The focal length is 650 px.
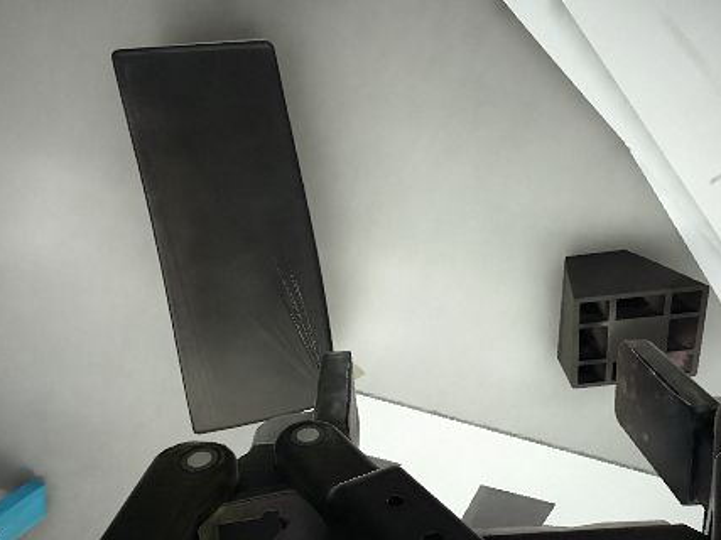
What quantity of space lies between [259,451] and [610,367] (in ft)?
0.590

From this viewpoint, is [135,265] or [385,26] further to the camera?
[135,265]

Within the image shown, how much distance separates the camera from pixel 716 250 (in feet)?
0.856

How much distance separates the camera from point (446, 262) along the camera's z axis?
0.263 metres

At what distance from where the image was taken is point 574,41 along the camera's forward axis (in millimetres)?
223

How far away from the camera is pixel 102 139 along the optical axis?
0.786ft

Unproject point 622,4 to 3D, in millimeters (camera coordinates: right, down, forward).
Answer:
(87, -88, 214)

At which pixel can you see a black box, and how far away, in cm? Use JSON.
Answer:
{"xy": [243, 253], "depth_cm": 21.0}

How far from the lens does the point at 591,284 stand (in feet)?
0.810

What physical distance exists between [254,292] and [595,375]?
14.6 centimetres

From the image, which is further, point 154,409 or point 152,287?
point 154,409

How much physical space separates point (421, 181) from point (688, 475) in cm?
14.7

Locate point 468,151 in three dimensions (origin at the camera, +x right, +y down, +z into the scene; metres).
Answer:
(0.040, -0.045, 0.243)

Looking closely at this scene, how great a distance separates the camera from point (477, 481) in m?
0.312

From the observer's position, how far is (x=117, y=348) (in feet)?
0.915

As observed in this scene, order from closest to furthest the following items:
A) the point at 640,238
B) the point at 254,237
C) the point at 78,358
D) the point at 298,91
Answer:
the point at 254,237, the point at 298,91, the point at 640,238, the point at 78,358

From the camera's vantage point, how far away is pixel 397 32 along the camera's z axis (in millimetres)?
224

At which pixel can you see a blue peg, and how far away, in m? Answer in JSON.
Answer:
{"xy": [16, 512], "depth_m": 0.297}

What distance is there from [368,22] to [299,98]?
0.117 feet

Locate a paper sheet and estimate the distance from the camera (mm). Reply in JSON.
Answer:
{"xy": [596, 78], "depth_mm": 228}
